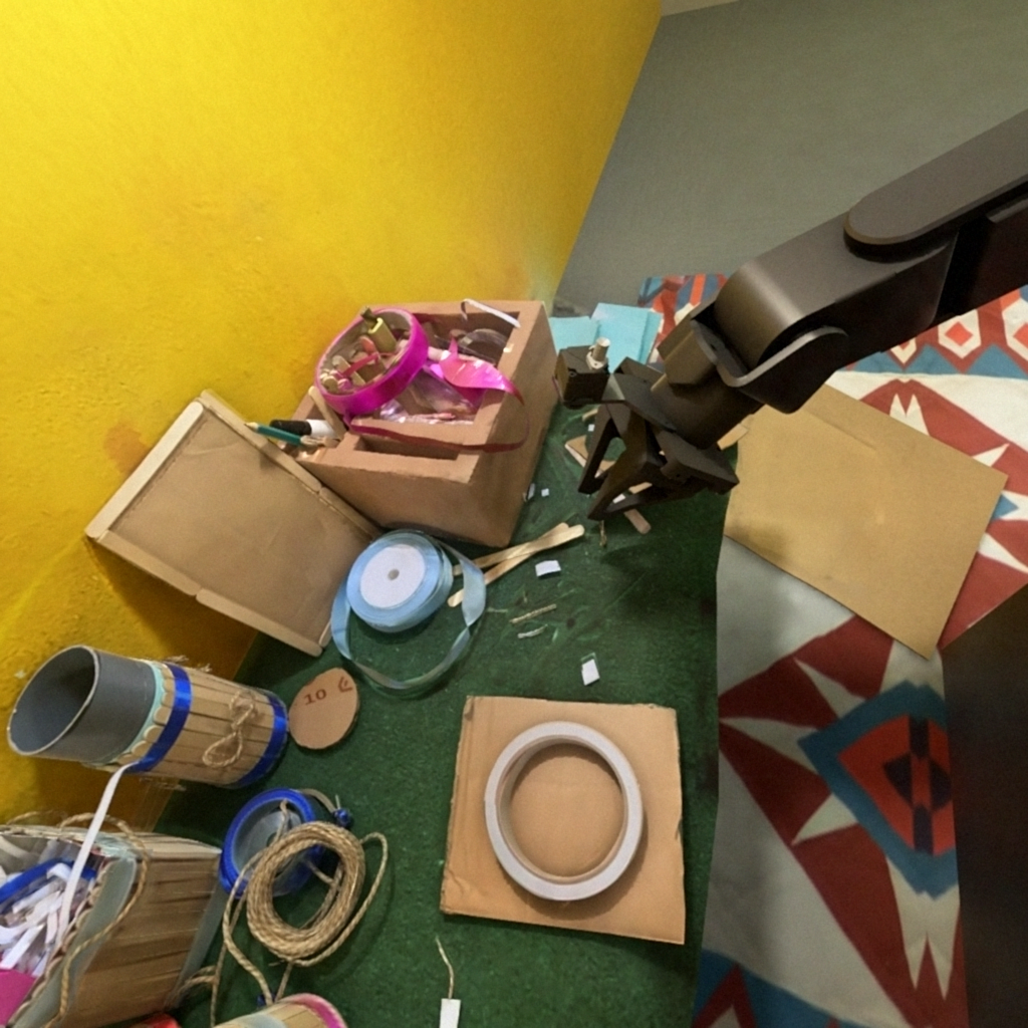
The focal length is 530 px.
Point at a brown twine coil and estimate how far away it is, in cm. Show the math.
Pixel: (338, 839)
Edges: (230, 891), (332, 951)
Apparent span = √((332 - 230)² + (951 - 891)²) = 118 px
Actual span ≈ 7.5 cm
Depth = focal length · actual span / apparent span = 530 · 7.5 / 118 = 33.7 cm
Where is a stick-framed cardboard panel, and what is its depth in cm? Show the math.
Pixel: (201, 531)
Edges: (195, 600), (305, 467)
Apparent span = √((305 - 195)² + (600 - 467)²) = 173 px
Actual span ≈ 13.1 cm
Depth = focal length · actual span / apparent span = 530 · 13.1 / 173 = 40.1 cm
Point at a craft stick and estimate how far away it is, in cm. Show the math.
Pixel: (514, 551)
Edges: (476, 565), (584, 529)
Apparent span = √((584 - 476)² + (565 - 529)²) = 114 px
Actual span ≈ 9.8 cm
Depth = focal length · actual span / apparent span = 530 · 9.8 / 114 = 45.6 cm
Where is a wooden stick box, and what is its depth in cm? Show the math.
Pixel: (150, 889)
Edges: (114, 773), (114, 1022)
Apparent span = 1022 - 773 = 249 px
Actual span ≈ 14.3 cm
Depth = focal length · actual span / apparent span = 530 · 14.3 / 249 = 30.4 cm
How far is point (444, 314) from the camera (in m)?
0.51
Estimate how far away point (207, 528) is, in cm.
39.8
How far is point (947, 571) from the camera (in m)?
0.62
